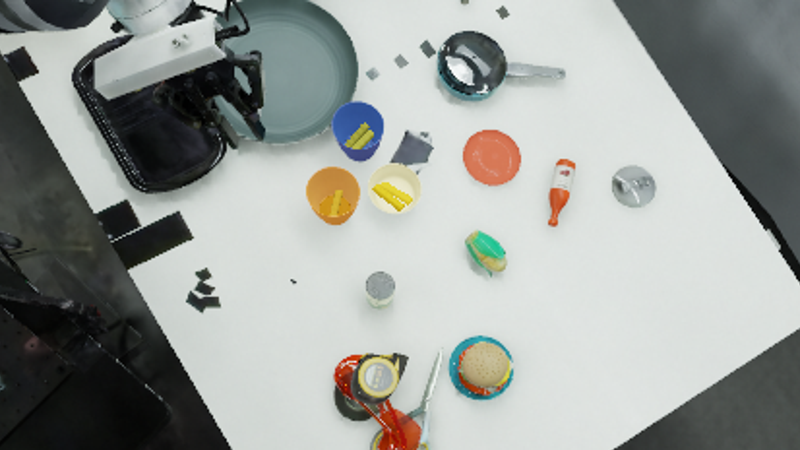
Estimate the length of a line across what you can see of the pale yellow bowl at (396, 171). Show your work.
Real size ≈ 8.3 cm
Opposite edges: (368, 188), (421, 188)
Size in the image = 421 − 368 = 53 px
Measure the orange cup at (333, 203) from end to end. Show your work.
Real size ≈ 8.7 cm
Opposite edges: (333, 166), (333, 224)
Size in the image = 224 − 166 = 58 px
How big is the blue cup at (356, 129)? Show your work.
Real size ≈ 8.5 cm
Opposite edges: (347, 157), (365, 103)
Size in the image = √((365 − 347)² + (157 − 103)²) = 57 px
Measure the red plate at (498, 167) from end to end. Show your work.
Real size ≈ 9.3 cm
Opposite edges: (463, 158), (521, 158)
Size in the image = 521 − 463 = 58 px
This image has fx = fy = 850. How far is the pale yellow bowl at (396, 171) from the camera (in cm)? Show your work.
Depth = focal length × real size ÷ size in the image = 850 × 8.3 ÷ 53 = 133.1 cm
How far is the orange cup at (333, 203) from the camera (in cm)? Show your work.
Depth = focal length × real size ÷ size in the image = 850 × 8.7 ÷ 58 = 127.5 cm
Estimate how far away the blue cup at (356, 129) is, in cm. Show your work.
Depth = focal length × real size ÷ size in the image = 850 × 8.5 ÷ 57 = 126.8 cm
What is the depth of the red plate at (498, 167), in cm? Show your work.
Depth = focal length × real size ÷ size in the image = 850 × 9.3 ÷ 58 = 136.3 cm
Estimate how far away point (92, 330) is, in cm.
127.4
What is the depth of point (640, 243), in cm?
138.3
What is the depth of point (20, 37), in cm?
130.0
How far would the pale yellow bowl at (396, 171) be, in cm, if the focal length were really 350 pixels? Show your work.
Depth = focal length × real size ÷ size in the image = 350 × 8.3 ÷ 53 = 54.8 cm
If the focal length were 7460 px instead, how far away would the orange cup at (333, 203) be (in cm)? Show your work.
Depth = focal length × real size ÷ size in the image = 7460 × 8.7 ÷ 58 = 1119.0 cm
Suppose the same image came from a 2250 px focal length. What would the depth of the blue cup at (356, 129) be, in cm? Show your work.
Depth = focal length × real size ÷ size in the image = 2250 × 8.5 ÷ 57 = 335.5 cm
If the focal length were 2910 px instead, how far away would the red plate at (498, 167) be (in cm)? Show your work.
Depth = focal length × real size ÷ size in the image = 2910 × 9.3 ÷ 58 = 466.6 cm
